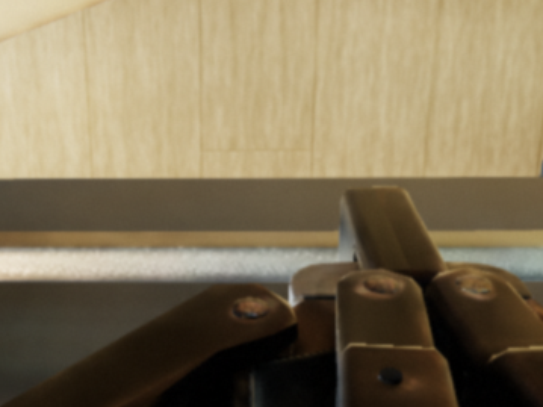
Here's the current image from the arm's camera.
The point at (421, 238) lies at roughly 5.8 inches from the camera.
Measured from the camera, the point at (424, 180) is 14.2 inches away.
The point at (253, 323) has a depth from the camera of 4.6 inches.
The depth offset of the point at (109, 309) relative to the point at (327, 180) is -4.0 inches.
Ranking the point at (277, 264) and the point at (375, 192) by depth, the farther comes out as the point at (277, 264).
